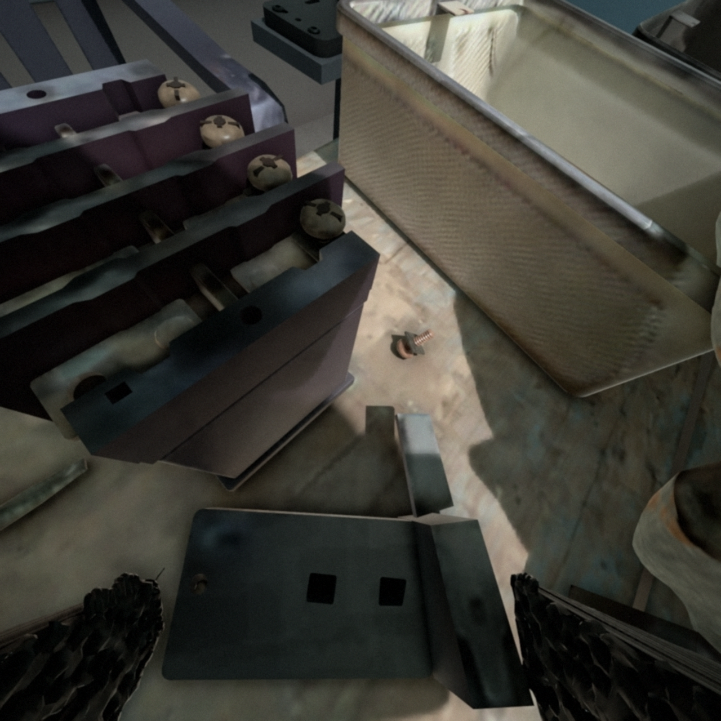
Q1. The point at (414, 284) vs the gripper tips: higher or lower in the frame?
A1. Higher.

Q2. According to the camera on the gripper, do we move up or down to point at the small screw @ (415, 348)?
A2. Up.

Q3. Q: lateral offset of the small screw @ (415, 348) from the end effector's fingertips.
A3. 2.8 centimetres to the right.

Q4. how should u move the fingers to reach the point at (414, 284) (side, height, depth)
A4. 3.2 centimetres to the right, then 9.8 centimetres up, then 7.1 centimetres forward.

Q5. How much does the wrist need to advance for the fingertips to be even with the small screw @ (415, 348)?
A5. 4.5 centimetres.

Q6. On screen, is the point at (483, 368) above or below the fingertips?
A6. Above.

